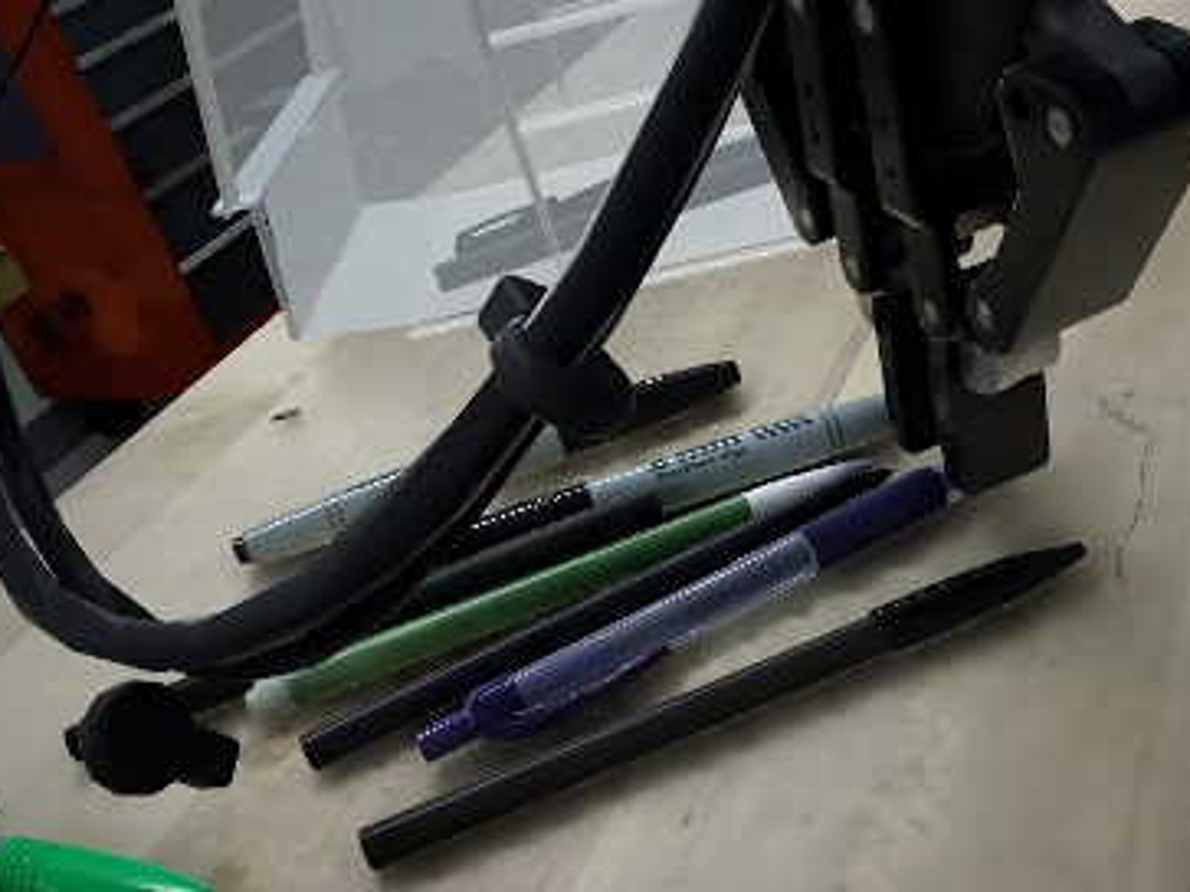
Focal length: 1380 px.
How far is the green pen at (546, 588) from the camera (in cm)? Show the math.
Actual span ≈ 14.7 cm
Endpoints: (249, 704), (874, 461)
Apparent span = √((874 − 249)² + (704 − 461)²) = 671 px
Distance = focal length × actual span / apparent span = 1380 × 14.7 / 671 = 30.2 cm
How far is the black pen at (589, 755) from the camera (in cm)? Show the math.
Actual span ≈ 10.4 cm
Endpoints: (362, 852), (884, 631)
Apparent span = √((884 − 362)² + (852 − 631)²) = 567 px
Distance = focal length × actual span / apparent span = 1380 × 10.4 / 567 = 25.3 cm
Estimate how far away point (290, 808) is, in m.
0.273
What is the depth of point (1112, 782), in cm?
23.2
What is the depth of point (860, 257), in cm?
27.9
